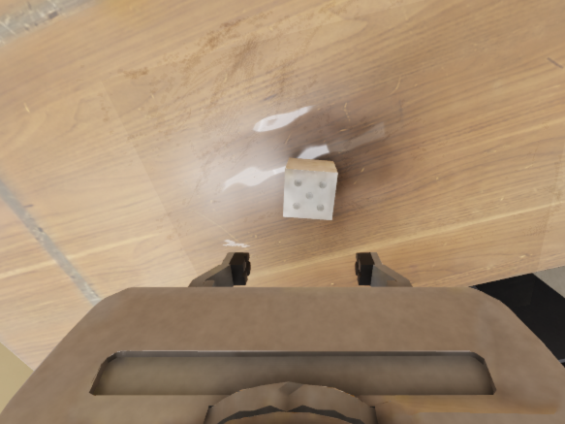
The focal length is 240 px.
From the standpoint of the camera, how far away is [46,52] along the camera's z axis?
0.28m

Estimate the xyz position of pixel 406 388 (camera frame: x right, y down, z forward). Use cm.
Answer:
(4.5, 6.2, 8.0)

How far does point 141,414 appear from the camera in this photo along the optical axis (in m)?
0.08

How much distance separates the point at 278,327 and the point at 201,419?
39 millimetres

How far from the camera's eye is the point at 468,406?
0.07m

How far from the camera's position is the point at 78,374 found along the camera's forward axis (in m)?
0.10

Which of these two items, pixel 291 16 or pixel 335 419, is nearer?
pixel 335 419

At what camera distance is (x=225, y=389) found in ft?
0.29

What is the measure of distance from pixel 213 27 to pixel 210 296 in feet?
0.84

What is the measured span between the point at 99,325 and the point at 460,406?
0.14 meters

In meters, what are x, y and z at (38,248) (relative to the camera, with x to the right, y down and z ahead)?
(-0.334, 0.052, 0.393)

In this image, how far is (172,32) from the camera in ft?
0.84

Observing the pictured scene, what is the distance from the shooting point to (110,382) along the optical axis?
96 millimetres

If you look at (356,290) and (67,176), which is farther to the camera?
(67,176)

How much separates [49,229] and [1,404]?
159.1 cm

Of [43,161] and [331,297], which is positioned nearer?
[331,297]

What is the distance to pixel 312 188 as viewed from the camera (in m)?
0.25
